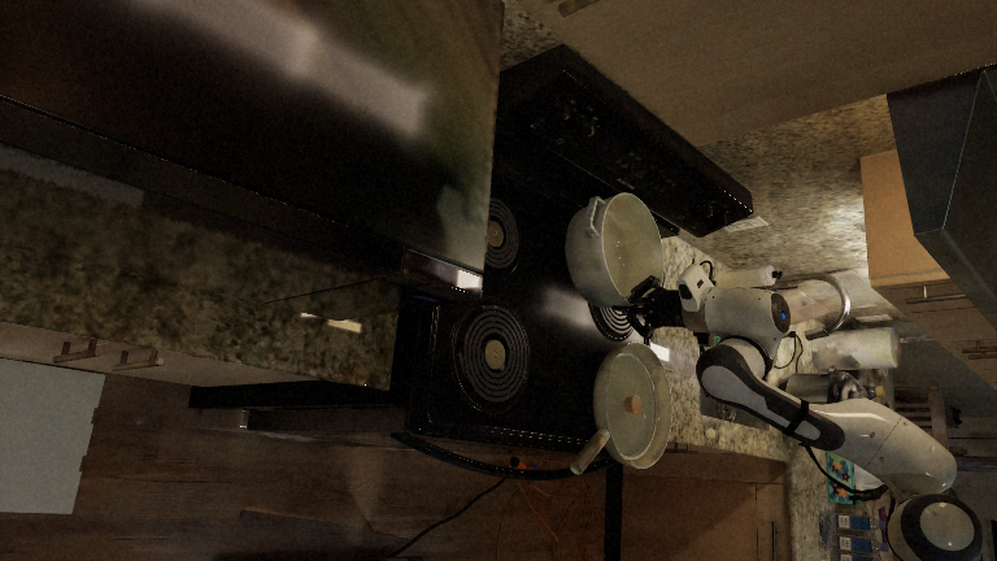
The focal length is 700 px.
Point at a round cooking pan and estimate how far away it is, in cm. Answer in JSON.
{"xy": [664, 433], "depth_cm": 168.7}
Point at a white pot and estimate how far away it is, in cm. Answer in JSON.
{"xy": [599, 270], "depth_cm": 139.9}
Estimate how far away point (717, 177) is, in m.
1.552
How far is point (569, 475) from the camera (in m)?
1.579
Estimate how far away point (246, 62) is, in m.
0.718
